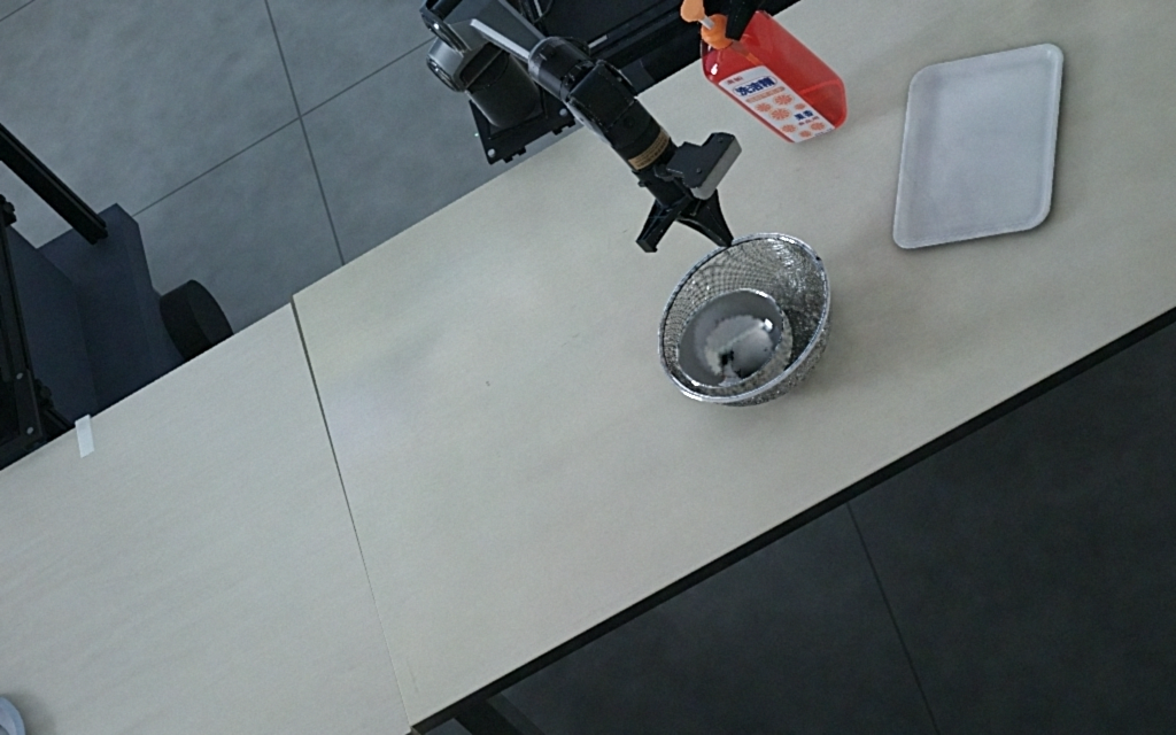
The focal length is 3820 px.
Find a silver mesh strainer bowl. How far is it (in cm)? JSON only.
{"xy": [691, 392], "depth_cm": 430.8}
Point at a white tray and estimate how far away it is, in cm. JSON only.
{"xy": [948, 168], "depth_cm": 439.6}
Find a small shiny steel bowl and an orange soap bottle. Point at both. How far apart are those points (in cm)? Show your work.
Small shiny steel bowl: pixel (739, 354), depth ≈ 438.3 cm
Orange soap bottle: pixel (794, 102), depth ≈ 442.8 cm
Offset in the image plane ≈ 29.9 cm
Depth offset = 442.8 - 438.3 = 4.5 cm
Straight-line distance = sqrt(offset in the image plane^2 + depth offset^2) = sqrt(29.9^2 + 4.5^2) = 30.2 cm
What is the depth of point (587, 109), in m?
4.165
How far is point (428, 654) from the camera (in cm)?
439.1
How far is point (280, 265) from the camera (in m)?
5.958
